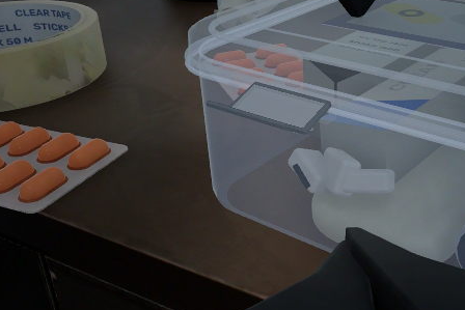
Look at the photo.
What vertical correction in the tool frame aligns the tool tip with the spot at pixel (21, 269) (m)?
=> 0.056 m down
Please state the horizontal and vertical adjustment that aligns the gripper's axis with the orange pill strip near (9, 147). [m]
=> 0.115 m left and 0.017 m down
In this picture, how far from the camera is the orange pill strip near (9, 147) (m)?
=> 0.225 m
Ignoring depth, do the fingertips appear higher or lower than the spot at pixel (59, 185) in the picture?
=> Lower
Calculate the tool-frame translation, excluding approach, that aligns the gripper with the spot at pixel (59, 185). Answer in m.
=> 0.089 m left and 0.021 m down
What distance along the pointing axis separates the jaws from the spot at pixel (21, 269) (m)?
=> 0.091 m
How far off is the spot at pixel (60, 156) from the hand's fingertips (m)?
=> 0.144 m
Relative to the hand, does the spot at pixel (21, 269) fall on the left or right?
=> Left
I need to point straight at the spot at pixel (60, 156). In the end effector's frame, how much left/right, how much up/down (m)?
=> 0.096 m left and 0.019 m down
